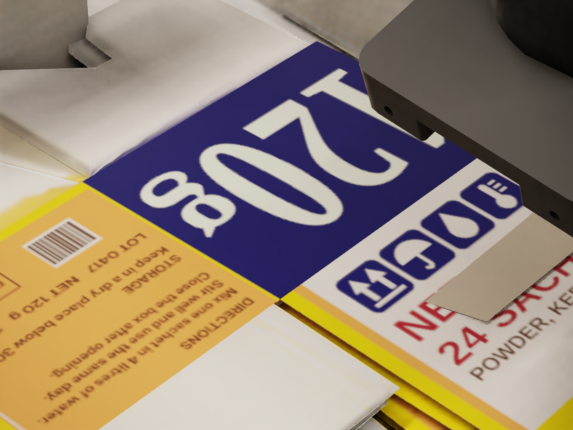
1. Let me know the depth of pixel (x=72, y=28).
About 543 mm.
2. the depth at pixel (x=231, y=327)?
About 439 mm.
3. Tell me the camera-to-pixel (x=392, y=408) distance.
About 430 mm.
